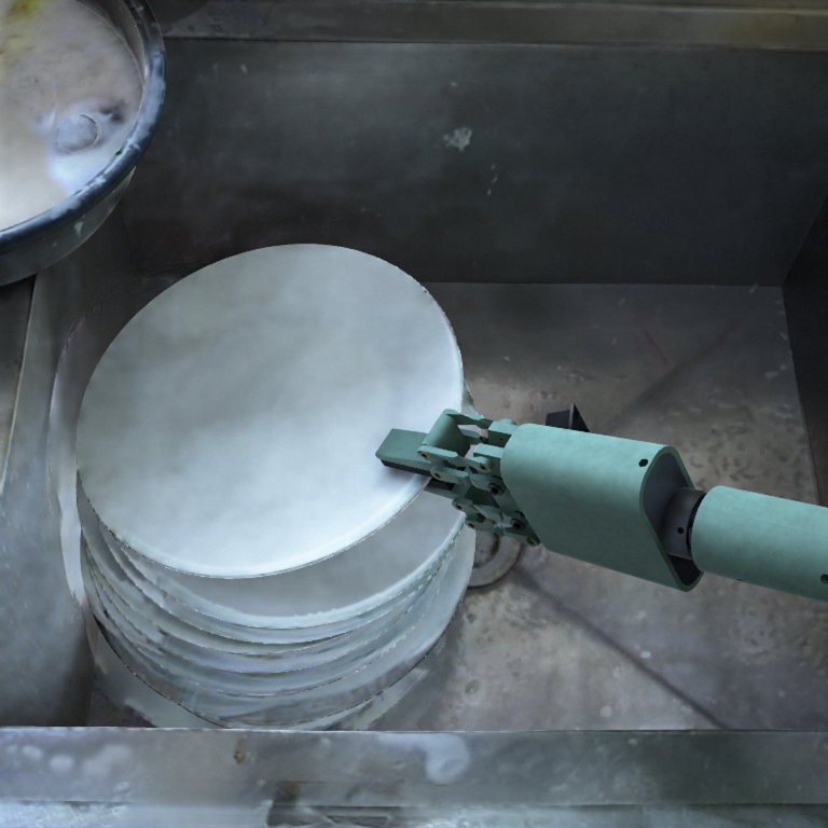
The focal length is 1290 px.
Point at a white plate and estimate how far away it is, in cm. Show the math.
Position in the image: (238, 446)
Edges: (89, 501), (449, 321)
Apparent size = √((449 − 89)² + (501 − 321)²) = 402 px
True size ≈ 26.7 cm
Depth = focal length × true size ÷ apparent size = 1290 × 26.7 ÷ 402 = 85.7 cm
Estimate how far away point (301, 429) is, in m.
0.867
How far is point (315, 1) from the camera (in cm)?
95.2
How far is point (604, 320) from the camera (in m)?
1.193
